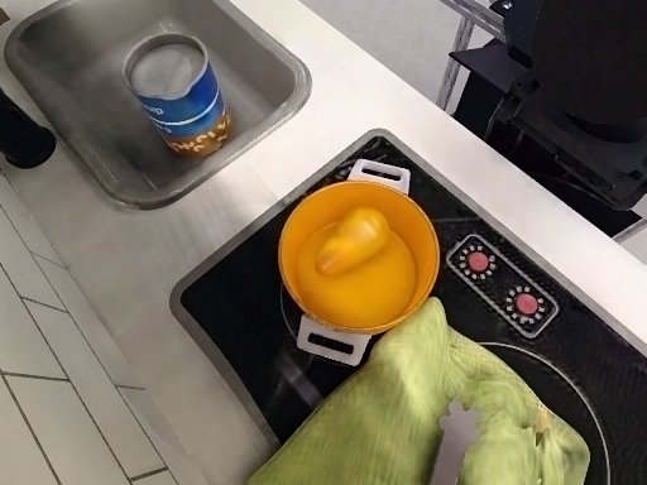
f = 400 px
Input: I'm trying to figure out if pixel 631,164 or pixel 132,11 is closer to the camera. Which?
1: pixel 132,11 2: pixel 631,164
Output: 2
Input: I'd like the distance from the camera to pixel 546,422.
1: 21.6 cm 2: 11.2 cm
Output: 1
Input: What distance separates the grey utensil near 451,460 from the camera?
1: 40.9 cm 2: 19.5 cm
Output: 2
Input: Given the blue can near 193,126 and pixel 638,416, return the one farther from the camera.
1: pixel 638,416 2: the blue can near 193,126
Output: 2
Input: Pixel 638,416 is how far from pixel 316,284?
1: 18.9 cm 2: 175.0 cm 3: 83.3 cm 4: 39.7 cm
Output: 1
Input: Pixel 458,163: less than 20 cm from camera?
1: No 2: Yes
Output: 1
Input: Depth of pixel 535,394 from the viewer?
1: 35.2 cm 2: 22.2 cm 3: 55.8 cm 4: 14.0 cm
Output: 2
